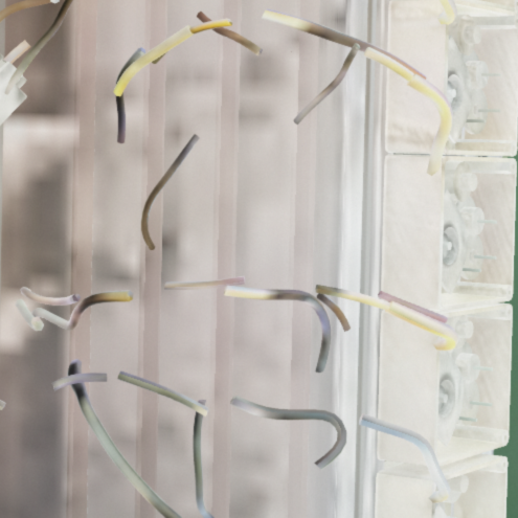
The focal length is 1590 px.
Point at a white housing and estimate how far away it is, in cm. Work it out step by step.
Position in the image: (470, 211)
Edge pixels: (446, 309), (450, 156)
Apparent span = √((450 − 446)² + (309 − 156)²) = 153 px
Real span ≈ 5.0 cm
Depth = focal length × real span / apparent span = 1590 × 5.0 / 153 = 52.0 cm
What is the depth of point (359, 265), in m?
0.505
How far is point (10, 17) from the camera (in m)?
0.557
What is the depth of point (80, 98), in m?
0.550
